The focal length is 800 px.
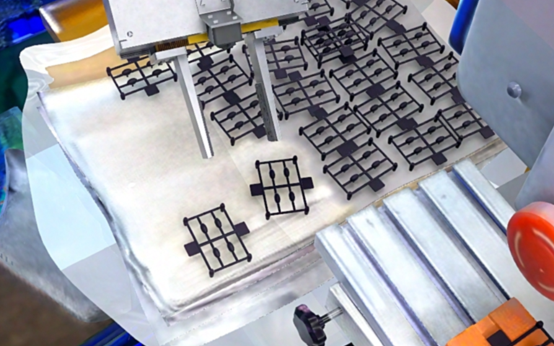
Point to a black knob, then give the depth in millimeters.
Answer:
[305,319], 568 millimeters

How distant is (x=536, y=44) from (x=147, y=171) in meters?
0.544

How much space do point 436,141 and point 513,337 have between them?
1.099 feet

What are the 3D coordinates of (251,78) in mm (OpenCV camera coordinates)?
(-27, -100, 852)

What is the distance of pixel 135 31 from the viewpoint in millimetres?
648

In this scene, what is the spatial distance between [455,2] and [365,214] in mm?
507

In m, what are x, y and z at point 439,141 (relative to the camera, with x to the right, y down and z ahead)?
(0.167, -0.033, 0.819)

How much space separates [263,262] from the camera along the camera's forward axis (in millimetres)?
746

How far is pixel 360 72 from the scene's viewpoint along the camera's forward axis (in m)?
0.880

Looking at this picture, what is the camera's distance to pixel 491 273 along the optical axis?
1.912 feet

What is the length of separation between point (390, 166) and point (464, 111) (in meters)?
0.108

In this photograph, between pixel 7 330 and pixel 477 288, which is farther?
pixel 7 330

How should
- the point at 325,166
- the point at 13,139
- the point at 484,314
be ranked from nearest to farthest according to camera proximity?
the point at 484,314
the point at 325,166
the point at 13,139

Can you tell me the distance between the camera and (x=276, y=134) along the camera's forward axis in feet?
2.269

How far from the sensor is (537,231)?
281mm

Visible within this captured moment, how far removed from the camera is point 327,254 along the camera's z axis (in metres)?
0.591

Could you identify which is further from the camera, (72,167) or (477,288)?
(72,167)

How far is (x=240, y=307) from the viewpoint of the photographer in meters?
0.775
